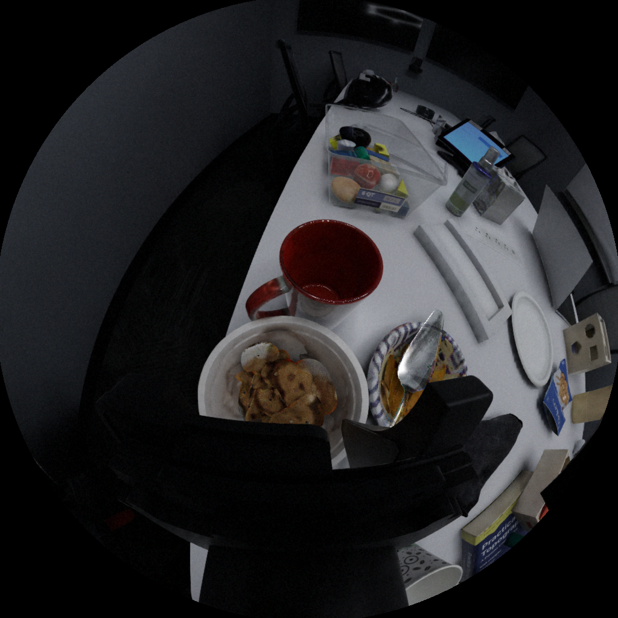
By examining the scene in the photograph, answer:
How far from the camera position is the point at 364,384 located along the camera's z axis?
0.595 ft

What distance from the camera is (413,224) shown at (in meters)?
0.357

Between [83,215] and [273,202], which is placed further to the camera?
[273,202]

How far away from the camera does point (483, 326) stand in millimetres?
259

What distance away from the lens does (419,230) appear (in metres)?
0.327

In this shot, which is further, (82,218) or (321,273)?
(82,218)

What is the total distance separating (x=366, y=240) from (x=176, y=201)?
163.0cm

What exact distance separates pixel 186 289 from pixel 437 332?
1.197m

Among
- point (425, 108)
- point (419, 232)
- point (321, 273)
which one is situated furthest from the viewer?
point (425, 108)

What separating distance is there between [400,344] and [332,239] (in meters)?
0.148

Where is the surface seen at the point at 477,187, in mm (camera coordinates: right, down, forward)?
(350, -252, 301)

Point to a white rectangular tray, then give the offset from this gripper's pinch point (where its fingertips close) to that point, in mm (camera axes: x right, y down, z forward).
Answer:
(457,258), offset (276, -177, 180)

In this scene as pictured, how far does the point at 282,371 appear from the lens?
0.219 meters

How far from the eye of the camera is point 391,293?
11.48 inches

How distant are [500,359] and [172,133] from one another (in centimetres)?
183.6

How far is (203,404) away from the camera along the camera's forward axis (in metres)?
0.161

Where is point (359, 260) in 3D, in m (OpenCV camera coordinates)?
(0.051, -0.048, 0.207)

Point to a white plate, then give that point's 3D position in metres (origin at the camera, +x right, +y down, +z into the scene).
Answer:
(538, 348), at (0.513, 0.089, 0.281)

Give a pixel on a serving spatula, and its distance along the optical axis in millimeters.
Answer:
(420, 367), 220 millimeters

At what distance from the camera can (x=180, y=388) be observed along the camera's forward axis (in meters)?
0.877
